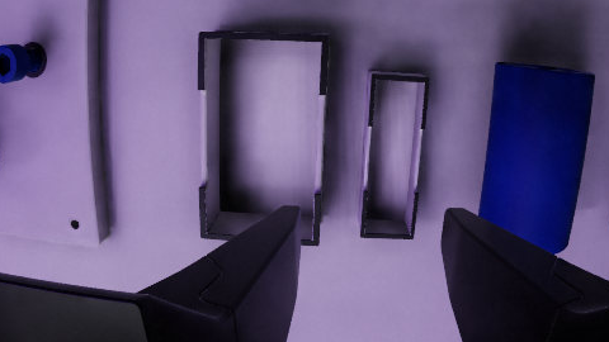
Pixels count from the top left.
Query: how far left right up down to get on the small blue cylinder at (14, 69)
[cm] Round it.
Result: Go 11 cm left and 3 cm up.
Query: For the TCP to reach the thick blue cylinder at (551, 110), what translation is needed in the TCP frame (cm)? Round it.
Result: 5 cm right, 2 cm up and 3 cm forward in the hand's frame.
